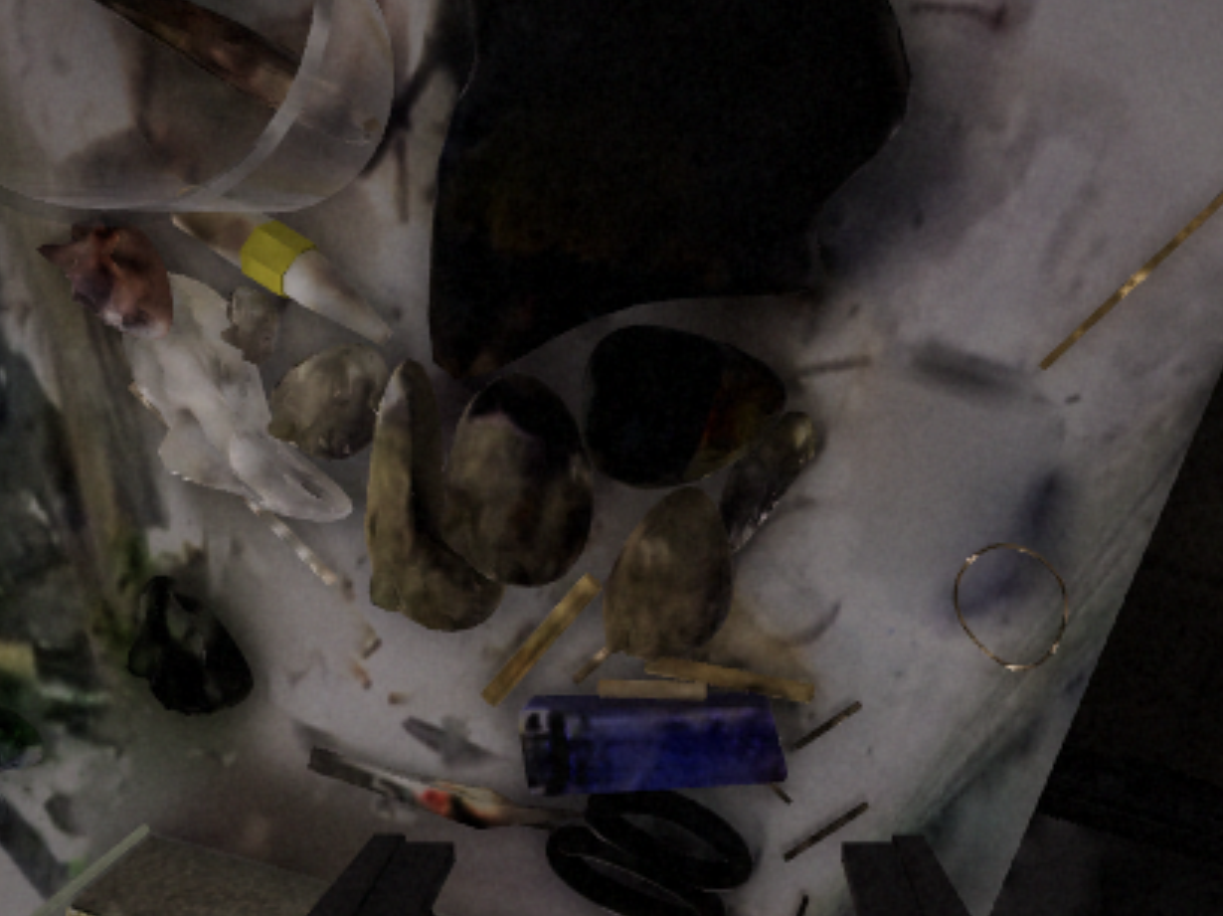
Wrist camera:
> narrower than 0.1m, the dark rock located at 642,413? (Y/N)
Y
> How wide is the rock located at 651,616, so I know how far to open the claw? Measure in metres.
roughly 0.040m
> Can you tell how far the large dark stone located at 586,183 is from the camera? Measure in metres.
roughly 0.227m
> Depth estimate for the dark rock located at 642,413, please. Measure in metres.
roughly 0.224m
